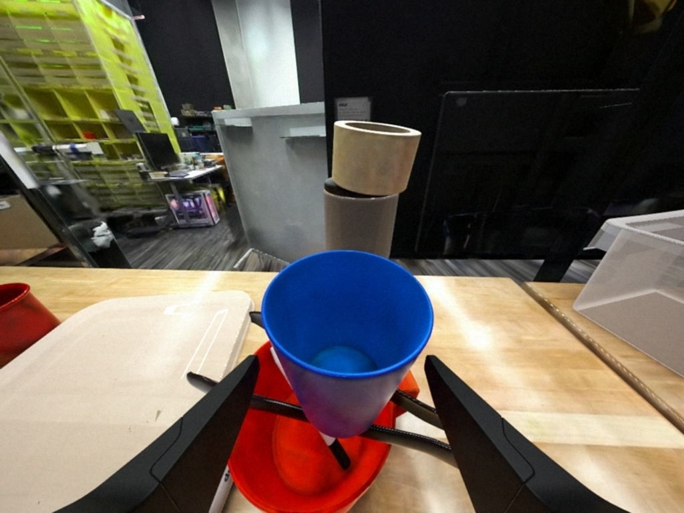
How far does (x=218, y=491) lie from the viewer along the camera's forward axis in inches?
6.55

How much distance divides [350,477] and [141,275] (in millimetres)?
538

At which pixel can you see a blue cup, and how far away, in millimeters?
[369, 326], 155 millimeters

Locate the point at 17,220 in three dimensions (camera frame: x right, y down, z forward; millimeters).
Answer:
(-1543, -170, 958)

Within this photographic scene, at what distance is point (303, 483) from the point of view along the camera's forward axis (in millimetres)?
179

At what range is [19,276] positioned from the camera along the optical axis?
1.429 ft

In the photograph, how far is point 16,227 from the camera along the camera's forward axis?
37.53 inches

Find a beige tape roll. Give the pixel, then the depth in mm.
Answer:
[389, 160], 136 mm

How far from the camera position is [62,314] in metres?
0.34

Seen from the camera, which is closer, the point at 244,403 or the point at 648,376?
the point at 244,403

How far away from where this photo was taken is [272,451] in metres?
0.20

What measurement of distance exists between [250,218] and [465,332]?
6.158ft

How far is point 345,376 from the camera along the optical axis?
0.222 ft

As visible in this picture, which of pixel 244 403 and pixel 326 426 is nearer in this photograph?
pixel 244 403

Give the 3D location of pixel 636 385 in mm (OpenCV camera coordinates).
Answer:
(373, 163, 256)

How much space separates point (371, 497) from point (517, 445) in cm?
19.0

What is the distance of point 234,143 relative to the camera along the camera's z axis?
1.50 metres

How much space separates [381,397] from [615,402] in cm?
35.5

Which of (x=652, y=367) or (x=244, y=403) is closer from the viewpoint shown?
(x=244, y=403)
